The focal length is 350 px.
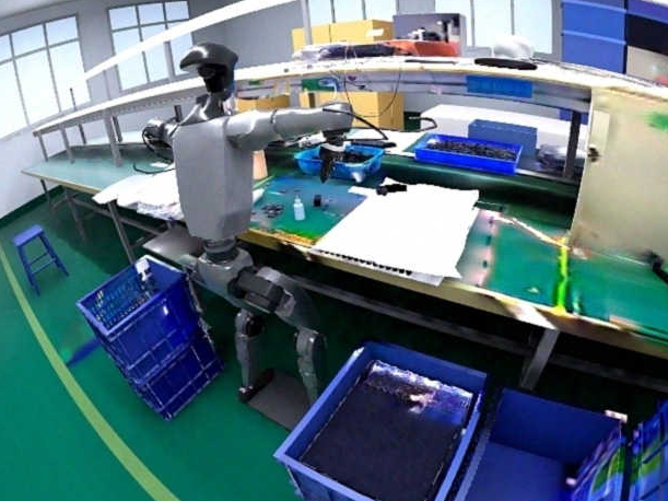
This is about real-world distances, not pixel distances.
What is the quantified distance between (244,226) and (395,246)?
0.370m

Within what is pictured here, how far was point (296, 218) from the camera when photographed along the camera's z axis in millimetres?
1012

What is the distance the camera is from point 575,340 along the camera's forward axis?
140.3 centimetres

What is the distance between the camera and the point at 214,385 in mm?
1435

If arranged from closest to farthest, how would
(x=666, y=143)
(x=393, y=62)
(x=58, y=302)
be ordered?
1. (x=666, y=143)
2. (x=393, y=62)
3. (x=58, y=302)

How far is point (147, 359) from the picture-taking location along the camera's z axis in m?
1.150

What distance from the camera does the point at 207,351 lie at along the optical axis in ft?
4.622

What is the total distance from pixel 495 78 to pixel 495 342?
35.50 inches

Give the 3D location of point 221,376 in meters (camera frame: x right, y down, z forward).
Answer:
(-0.510, 0.569, 1.477)

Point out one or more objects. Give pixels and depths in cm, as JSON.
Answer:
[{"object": "blue crate", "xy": [164, 335], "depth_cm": 119.6}, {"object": "large plastic bag", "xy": [125, 201], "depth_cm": 120.6}, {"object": "blue basket", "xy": [365, 169], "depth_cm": 123.8}, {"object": "white sheet", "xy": [423, 233], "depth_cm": 83.9}]

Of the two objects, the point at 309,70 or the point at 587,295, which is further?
the point at 309,70

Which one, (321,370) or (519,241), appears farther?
(321,370)

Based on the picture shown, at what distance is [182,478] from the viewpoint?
104.5 centimetres

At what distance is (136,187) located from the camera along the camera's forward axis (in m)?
1.311

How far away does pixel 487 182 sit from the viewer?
1.175 metres

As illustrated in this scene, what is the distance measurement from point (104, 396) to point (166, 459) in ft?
1.768

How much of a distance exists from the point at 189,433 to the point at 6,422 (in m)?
1.185

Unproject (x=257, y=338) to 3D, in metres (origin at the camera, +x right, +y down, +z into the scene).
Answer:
(-0.286, 0.328, 1.275)
